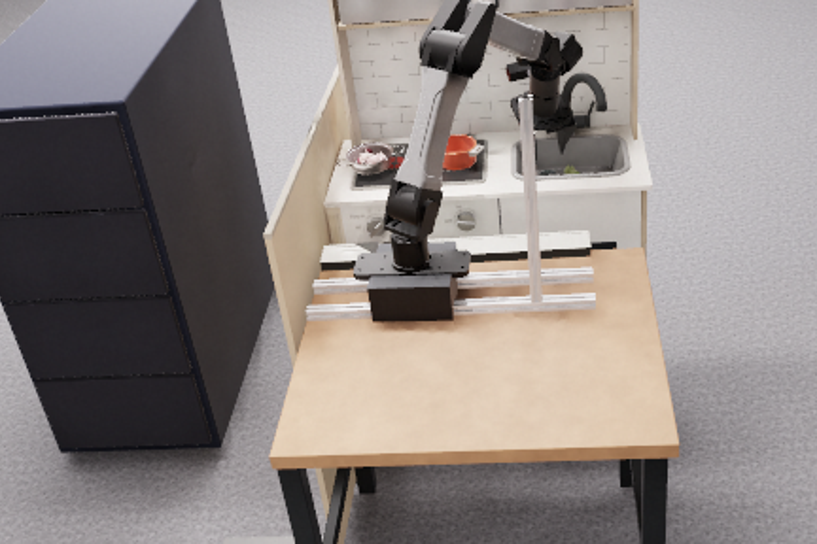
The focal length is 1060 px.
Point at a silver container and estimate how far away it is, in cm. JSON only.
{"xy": [382, 165], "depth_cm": 213.2}
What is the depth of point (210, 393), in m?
2.36
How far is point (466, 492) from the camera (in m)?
2.27
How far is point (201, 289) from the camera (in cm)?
232.7
